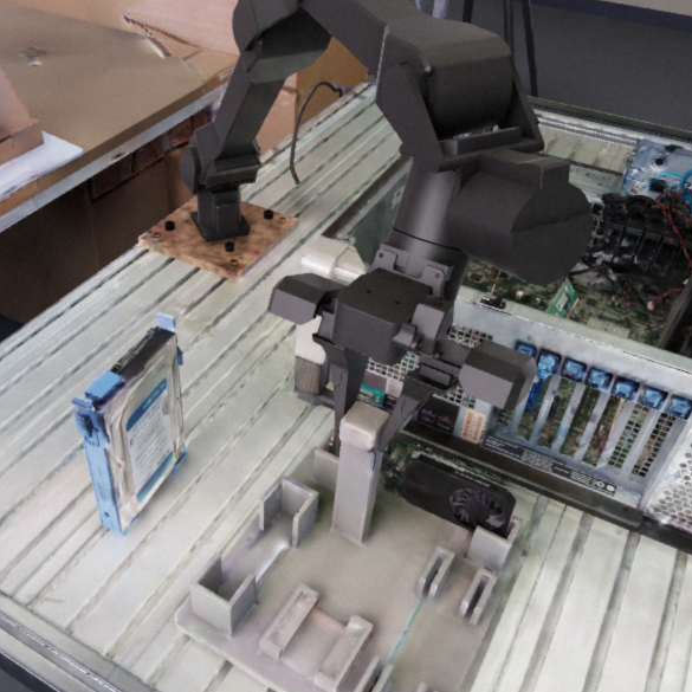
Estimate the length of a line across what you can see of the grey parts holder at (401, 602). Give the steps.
Real size ≈ 20.3 cm
Edge pixels: (259, 504), (478, 646)
Size in the image = sqrt((478 - 259)^2 + (646 - 504)^2) = 261 px
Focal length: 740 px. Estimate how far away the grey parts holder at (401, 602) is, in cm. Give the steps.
Distance = focal length * real size / size in the image = 740 * 20.3 / 261 = 57.6 cm
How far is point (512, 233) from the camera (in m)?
0.398
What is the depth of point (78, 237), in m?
1.778
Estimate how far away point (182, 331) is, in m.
0.843
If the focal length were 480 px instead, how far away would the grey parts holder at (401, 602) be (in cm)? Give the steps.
Distance = focal length * real size / size in the image = 480 * 20.3 / 261 = 37.3 cm
